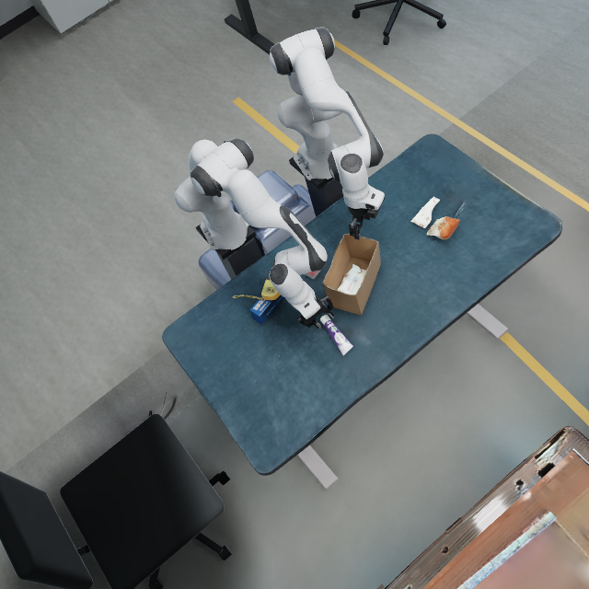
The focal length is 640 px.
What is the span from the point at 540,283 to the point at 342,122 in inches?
60.95

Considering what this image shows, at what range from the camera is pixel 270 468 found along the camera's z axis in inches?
83.64

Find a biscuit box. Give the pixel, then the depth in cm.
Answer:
(259, 316), 237.5 cm

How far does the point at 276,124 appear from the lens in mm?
3982

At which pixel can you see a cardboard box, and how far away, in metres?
(364, 249), 2.385 metres

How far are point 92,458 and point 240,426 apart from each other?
1219mm

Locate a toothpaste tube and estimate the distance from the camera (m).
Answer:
[332,330], 2.306 m

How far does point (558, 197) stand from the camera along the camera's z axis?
3310 mm

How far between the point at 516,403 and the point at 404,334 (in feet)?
2.85

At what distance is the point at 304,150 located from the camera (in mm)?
2657

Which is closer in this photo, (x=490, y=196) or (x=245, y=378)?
(x=245, y=378)

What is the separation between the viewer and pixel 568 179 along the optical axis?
3352mm

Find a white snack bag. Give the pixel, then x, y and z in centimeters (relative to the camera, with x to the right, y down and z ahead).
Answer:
(429, 206), at (52.7, -34.4, 250.8)

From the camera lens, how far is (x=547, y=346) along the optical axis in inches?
115.04

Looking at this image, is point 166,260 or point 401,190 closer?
point 401,190

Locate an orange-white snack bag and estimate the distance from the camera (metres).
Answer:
(447, 224), 2.389 metres

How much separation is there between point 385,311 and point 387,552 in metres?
1.03

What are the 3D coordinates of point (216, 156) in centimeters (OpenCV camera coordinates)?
(-24.1, -42.6, 198.6)

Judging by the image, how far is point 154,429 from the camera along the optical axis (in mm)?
2596

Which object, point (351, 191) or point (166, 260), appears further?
point (166, 260)

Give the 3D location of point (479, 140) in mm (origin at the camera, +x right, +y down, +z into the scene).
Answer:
(1036, -865, 3602)

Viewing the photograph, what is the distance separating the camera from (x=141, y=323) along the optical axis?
3431mm
